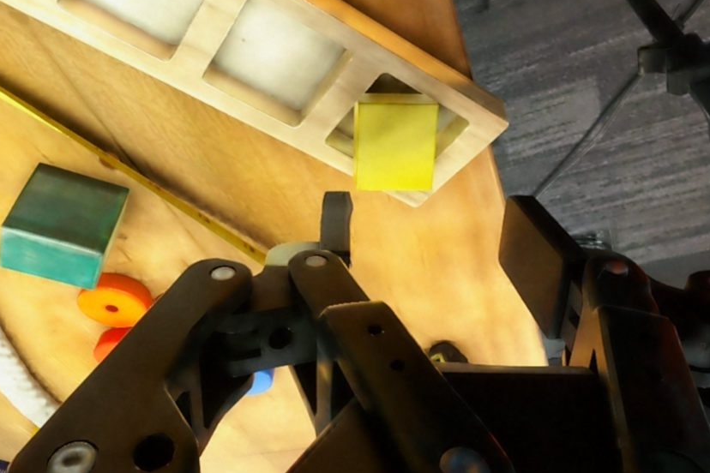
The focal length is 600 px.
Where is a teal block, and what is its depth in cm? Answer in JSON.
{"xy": [64, 215], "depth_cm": 24.2}
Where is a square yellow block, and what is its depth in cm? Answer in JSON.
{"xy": [388, 158], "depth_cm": 21.2}
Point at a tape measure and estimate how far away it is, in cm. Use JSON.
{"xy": [243, 247], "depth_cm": 26.7}
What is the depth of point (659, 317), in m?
0.099
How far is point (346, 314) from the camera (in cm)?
9.8
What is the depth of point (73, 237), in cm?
23.7
